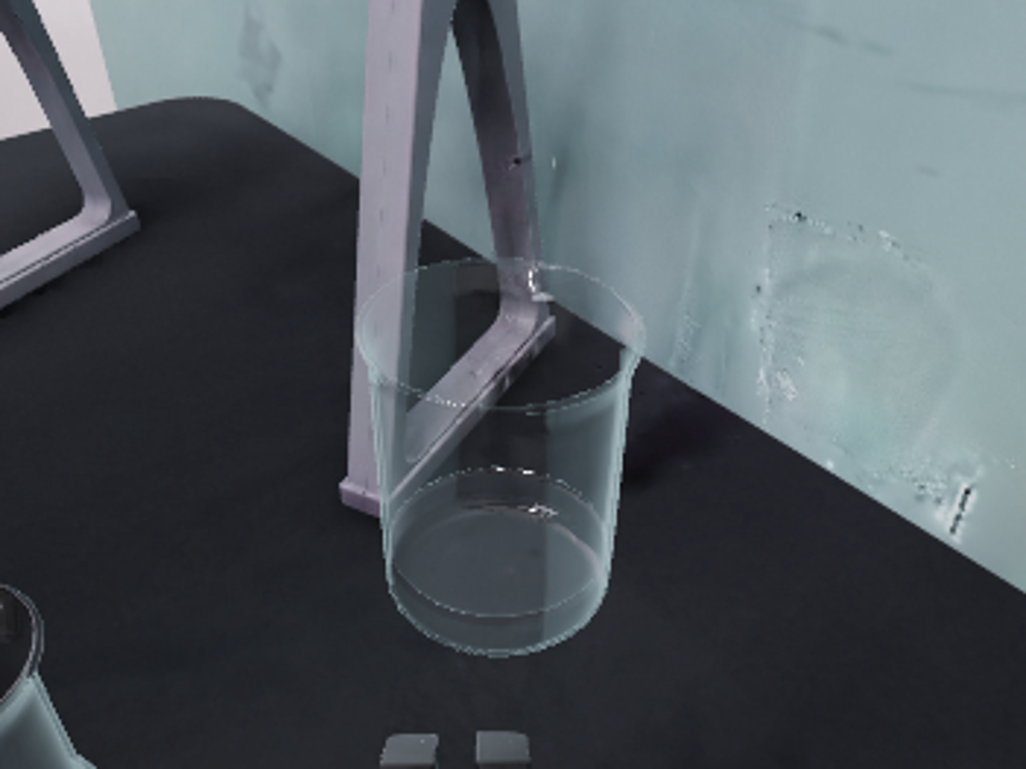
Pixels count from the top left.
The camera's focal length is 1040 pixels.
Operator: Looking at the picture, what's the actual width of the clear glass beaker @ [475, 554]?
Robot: It's about 8.2cm across.
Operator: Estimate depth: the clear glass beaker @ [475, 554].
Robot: Somewhere near 34.5cm.
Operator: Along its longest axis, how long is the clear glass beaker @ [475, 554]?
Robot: 14.3cm, roughly.
